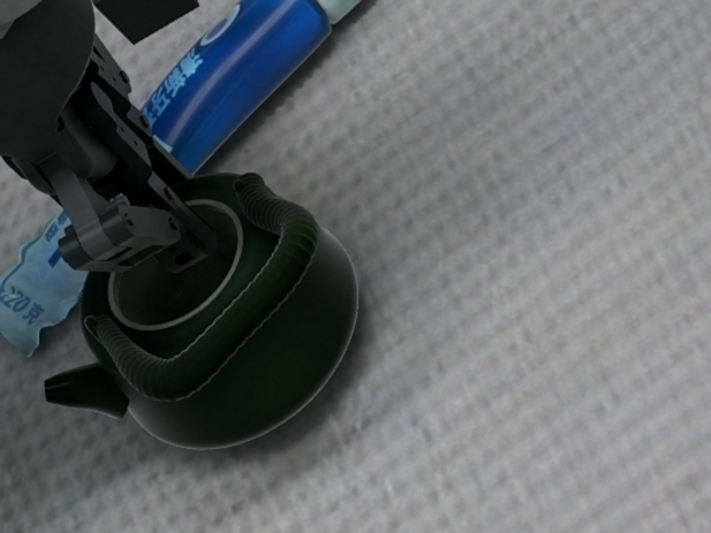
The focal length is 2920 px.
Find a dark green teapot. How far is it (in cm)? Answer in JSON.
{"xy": [271, 275], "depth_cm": 98.1}
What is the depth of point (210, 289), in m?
1.11
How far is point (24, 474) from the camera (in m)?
1.11
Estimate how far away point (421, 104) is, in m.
1.12
